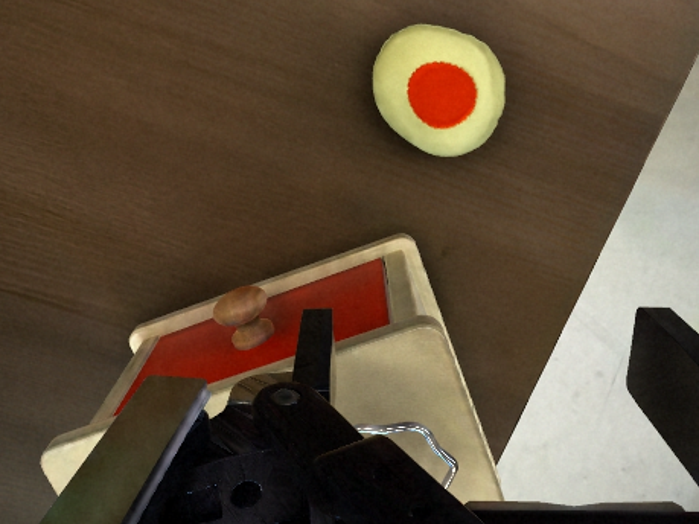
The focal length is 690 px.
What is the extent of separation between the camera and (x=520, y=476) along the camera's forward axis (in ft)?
4.01

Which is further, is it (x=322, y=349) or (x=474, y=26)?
(x=474, y=26)

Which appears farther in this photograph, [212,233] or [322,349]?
[212,233]

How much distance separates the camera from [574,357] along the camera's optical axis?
1145 mm

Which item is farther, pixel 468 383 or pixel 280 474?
pixel 468 383

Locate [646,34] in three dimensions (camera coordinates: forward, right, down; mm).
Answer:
(295, 126, -96)

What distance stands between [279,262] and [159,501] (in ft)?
0.78

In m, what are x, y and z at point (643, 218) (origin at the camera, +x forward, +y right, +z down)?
(1.066, 0.449, -0.066)

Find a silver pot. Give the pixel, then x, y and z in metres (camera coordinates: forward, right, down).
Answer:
(445,483), at (0.209, 0.029, 0.067)

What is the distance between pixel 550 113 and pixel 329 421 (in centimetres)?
23.6

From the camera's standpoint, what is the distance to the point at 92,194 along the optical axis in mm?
318

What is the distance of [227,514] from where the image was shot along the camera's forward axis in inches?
4.41

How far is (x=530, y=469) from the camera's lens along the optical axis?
121.9cm

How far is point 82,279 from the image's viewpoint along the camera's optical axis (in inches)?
13.07

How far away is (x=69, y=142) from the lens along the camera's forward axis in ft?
1.02

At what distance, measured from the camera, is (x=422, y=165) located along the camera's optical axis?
31.3 centimetres

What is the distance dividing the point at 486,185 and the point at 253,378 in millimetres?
209

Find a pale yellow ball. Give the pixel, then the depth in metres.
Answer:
(434, 104), 0.271 metres

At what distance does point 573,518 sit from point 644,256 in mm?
1085
